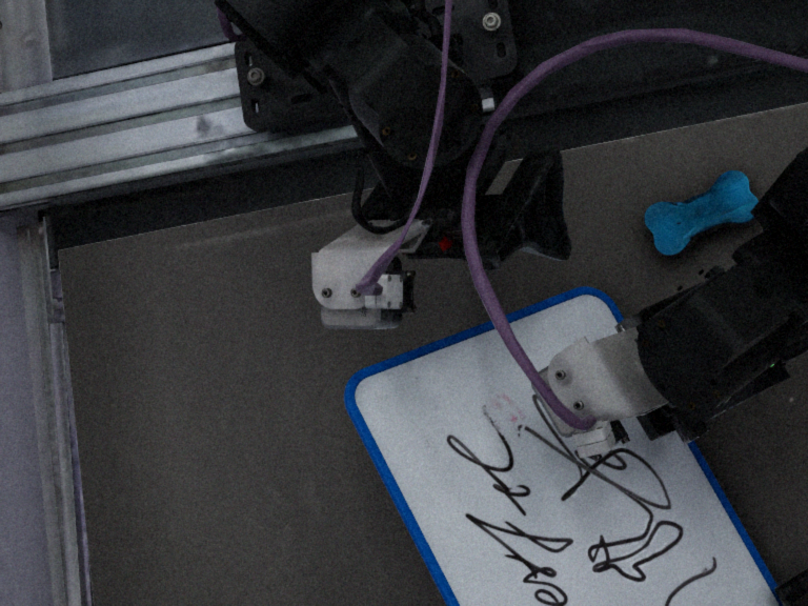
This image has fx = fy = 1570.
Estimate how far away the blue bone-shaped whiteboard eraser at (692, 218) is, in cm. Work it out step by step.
Real size ~ 6.9 cm
Edges: (653, 236), (751, 193)
Size in pixels = sqrt((751 - 653)**2 + (236 - 193)**2) = 107 px
Depth = focal length * real size / size in pixels = 1570 * 6.9 / 107 = 101.2 cm
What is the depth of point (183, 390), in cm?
113.5
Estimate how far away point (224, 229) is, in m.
1.143
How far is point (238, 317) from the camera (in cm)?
113.2
